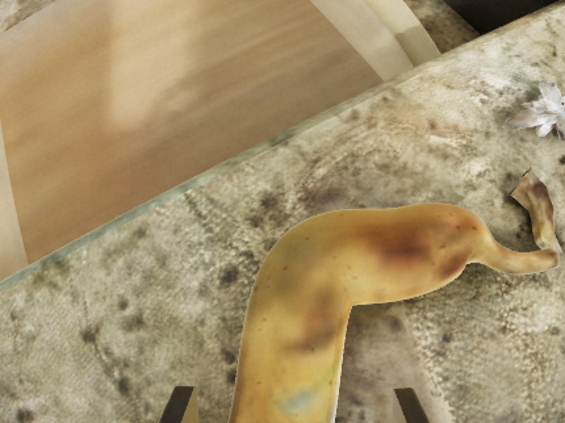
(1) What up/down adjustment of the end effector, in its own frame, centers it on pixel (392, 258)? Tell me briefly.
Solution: Shift 4.2 cm up.
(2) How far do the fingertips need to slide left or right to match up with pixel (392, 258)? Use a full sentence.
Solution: The left-right offset of pixel (392, 258) with respect to the end effector is 3.2 cm right.
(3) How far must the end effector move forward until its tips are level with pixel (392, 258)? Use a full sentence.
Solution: Depth-wise, along the approach, pixel (392, 258) lies in front of the fingers by 2.6 cm.
